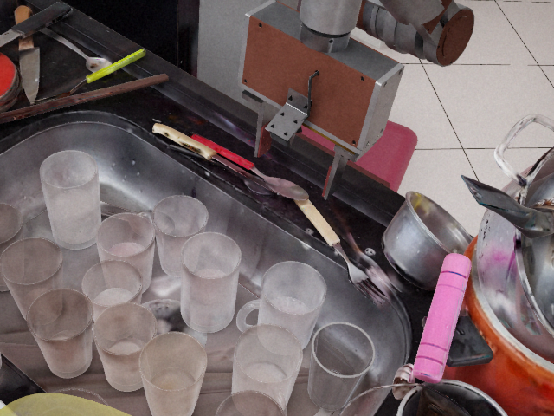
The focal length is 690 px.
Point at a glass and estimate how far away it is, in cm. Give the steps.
Position in the image: (53, 325)
Edges: (59, 287), (59, 377)
Size in pixels = 377 - 287 = 90 px
Actual size ≈ 10.7 cm
Depth = focal length · actual size / size in pixels = 690 · 10.7 / 90 = 82.0 cm
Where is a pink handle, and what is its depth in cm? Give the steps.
Position in the image: (435, 343)
Edges: (425, 382), (459, 253)
Size in pixels = √((459 - 425)² + (382 - 253)²) = 133 px
Actual size ≈ 11.2 cm
Depth = focal length · actual size / size in pixels = 690 · 11.2 / 133 = 58.1 cm
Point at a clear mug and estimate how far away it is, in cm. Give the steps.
Position in the image: (293, 306)
Edges: (260, 292), (318, 315)
Size in pixels = √((318 - 260)² + (315 - 292)²) = 62 px
Actual size ≈ 7.3 cm
Depth = focal length · actual size / size in pixels = 690 · 7.3 / 62 = 81.2 cm
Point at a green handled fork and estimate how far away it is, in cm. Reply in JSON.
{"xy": [143, 52], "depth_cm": 99.3}
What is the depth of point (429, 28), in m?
0.761
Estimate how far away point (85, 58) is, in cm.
101.6
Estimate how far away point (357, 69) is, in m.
0.604
